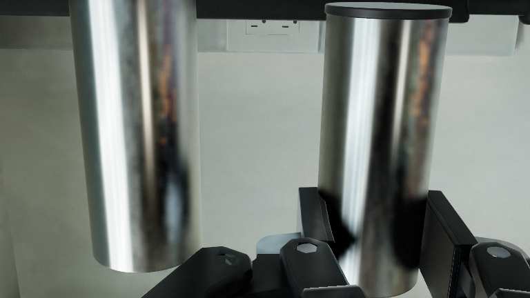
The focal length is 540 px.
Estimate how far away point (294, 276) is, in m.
0.111
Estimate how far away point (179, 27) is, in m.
0.132
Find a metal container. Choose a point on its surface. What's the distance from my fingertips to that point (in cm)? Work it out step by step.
Where the fingertips would meet: pixel (365, 217), depth ≈ 16.9 cm
Metal container: pixel (370, 203), depth ≈ 14.5 cm
Ahead = object depth - fingertip depth = 14.5 - 16.9 = -2.4 cm
Right of the fingertips ≈ -0.3 cm
Down from the fingertips ≈ -0.7 cm
Straight-line distance = √(ahead² + right² + down²) = √((-2.4)² + (-0.3)² + (-0.7)²) = 2.5 cm
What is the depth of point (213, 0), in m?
0.378
